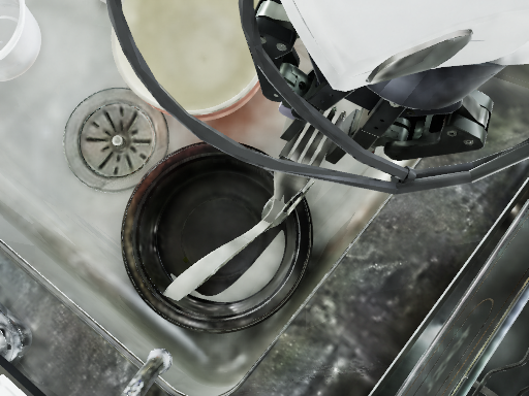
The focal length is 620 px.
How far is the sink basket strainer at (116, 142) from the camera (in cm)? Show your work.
Actual span: about 8.2 cm
Opposite edges: (116, 103), (116, 177)
Apparent span = 177 - 103 = 74 px
Depth = focal length * actual span / apparent span = 620 * 8.2 / 74 = 68.7 cm
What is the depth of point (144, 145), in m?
0.68
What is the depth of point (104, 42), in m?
0.68
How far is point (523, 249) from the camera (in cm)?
36.3
